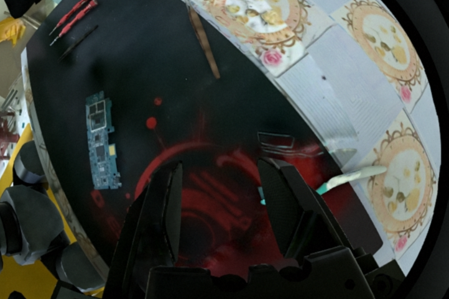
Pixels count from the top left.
the blue circuit board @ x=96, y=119 lateral displacement from the gripper axis (centimetres)	left: 14
closer object to fingertips the red screwdriver @ x=81, y=14 vs the brown tweezers @ x=208, y=52	brown tweezers
the blue circuit board axial distance ahead of gripper (centimetres)	12
